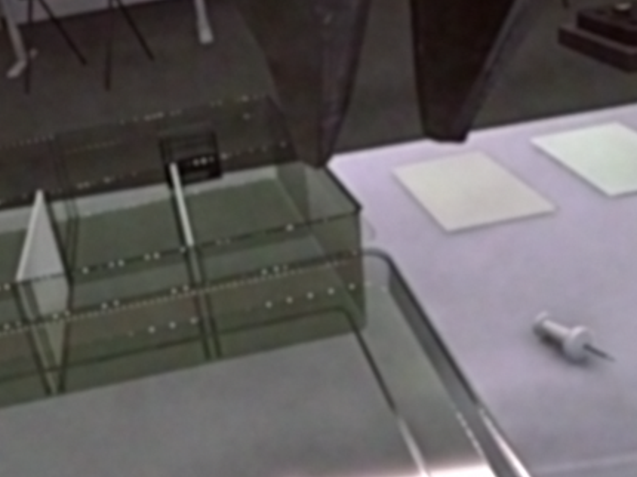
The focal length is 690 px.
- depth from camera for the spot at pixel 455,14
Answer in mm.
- 152 millimetres
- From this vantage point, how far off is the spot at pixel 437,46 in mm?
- 162 millimetres
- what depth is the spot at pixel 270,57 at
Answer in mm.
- 156 millimetres
